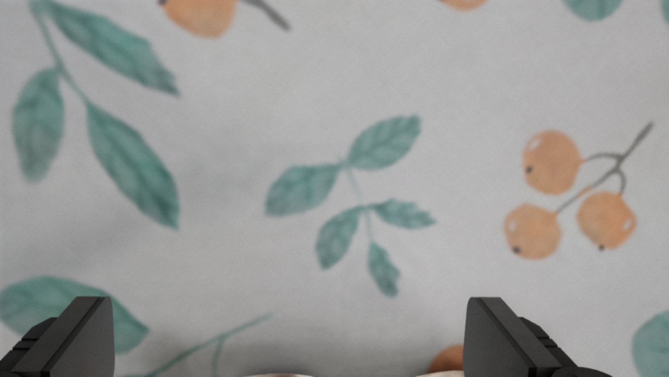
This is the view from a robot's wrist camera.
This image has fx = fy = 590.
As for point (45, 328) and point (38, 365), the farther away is point (45, 328).
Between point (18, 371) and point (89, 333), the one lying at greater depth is point (89, 333).
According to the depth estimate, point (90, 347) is 0.124 m from the camera.
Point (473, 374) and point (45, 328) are 0.097 m apart.
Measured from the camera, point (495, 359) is 0.127 m away.
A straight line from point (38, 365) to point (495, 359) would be 0.089 m long.
